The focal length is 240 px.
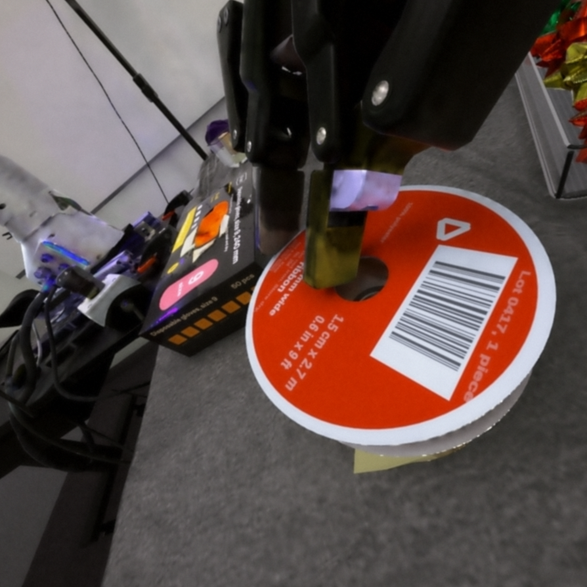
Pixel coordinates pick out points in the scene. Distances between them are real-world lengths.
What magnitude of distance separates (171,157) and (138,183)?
0.202m

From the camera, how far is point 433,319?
2.59 inches

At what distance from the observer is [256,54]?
0.077 metres

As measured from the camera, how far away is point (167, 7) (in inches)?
31.48

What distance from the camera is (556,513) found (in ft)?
0.281

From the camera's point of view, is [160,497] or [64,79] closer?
[160,497]

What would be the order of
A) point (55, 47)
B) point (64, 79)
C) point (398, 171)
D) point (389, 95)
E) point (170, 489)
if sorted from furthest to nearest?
point (64, 79)
point (55, 47)
point (170, 489)
point (398, 171)
point (389, 95)

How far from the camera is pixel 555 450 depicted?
3.64 inches

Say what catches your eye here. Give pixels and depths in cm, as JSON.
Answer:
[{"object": "emergency stop box", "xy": [111, 295], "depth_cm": 39.1}, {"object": "red ribbon spool", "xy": [473, 347], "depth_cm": 5.8}]

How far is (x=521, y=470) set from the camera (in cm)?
9.5

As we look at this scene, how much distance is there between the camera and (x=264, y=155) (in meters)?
0.100

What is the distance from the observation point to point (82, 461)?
1106mm

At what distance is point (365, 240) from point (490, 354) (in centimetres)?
5.6

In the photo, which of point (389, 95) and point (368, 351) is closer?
point (389, 95)

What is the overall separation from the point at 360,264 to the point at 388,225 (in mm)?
19

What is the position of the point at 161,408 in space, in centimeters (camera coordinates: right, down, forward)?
(-12.2, 10.6, 24.3)

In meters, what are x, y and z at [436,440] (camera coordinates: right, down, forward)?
(0.042, 0.042, 0.071)

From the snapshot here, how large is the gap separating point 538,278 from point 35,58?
146.3 centimetres
